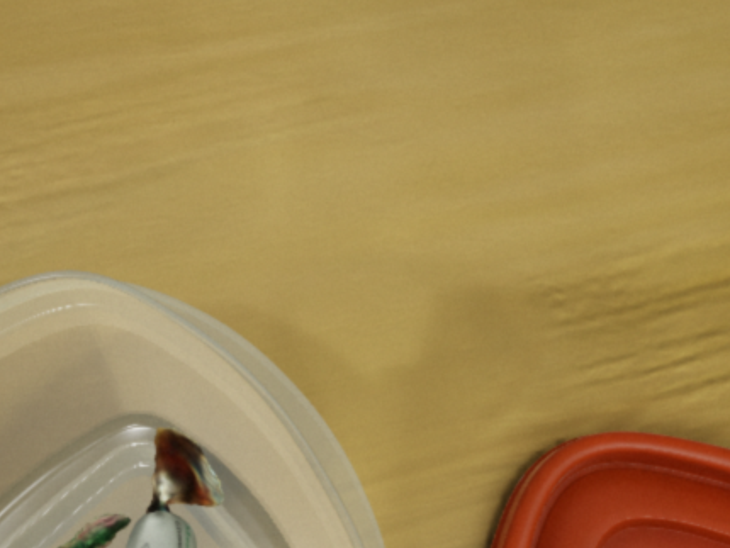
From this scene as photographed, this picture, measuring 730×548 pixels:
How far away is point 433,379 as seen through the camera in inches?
8.64

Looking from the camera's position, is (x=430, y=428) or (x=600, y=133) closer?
(x=430, y=428)

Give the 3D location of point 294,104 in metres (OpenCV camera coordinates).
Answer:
(-0.025, -0.059, 0.260)

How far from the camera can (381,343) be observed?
0.735ft

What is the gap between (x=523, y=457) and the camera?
0.691ft

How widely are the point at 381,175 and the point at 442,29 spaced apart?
6.7 cm

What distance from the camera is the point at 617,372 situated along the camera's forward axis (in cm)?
22.1

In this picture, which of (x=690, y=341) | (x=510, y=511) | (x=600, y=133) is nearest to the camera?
(x=510, y=511)

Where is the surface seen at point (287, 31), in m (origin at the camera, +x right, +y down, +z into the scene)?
(-0.028, -0.090, 0.274)

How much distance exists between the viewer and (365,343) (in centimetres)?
22.4

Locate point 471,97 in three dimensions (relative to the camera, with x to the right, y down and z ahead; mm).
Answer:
(37, -62, 262)

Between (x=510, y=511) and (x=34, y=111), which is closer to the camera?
(x=510, y=511)

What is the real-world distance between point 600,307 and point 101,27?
20.3 cm

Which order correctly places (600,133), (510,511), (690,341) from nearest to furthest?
(510,511) → (690,341) → (600,133)

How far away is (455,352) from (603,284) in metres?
0.052

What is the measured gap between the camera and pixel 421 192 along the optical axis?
246mm

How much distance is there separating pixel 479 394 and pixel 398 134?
0.307ft

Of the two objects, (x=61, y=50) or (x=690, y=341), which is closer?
(x=690, y=341)

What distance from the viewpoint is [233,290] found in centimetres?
23.1

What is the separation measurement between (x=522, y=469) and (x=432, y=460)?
0.083ft

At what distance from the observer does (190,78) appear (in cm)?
26.4

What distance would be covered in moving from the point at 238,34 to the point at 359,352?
130 millimetres

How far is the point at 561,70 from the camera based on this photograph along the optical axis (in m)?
0.268
